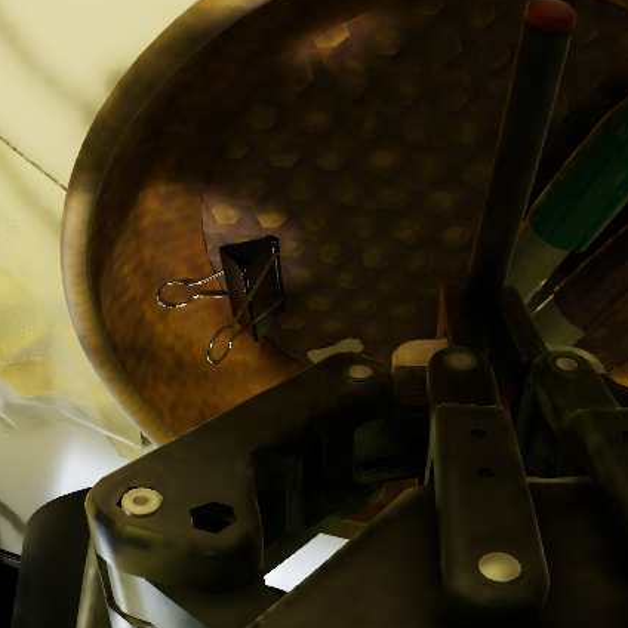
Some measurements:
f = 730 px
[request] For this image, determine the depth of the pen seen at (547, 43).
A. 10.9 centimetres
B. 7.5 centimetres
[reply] A
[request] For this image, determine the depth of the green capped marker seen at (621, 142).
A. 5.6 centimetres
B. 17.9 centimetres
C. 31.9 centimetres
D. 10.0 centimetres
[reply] B
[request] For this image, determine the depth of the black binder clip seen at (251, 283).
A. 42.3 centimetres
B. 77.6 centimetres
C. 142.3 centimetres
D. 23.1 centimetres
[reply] D
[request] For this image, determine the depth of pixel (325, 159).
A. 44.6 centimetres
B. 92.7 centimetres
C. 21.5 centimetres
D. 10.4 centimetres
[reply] C
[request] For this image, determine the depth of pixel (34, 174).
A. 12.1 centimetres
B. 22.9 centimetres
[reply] B
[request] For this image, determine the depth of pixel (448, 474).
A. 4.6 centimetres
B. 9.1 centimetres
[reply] B
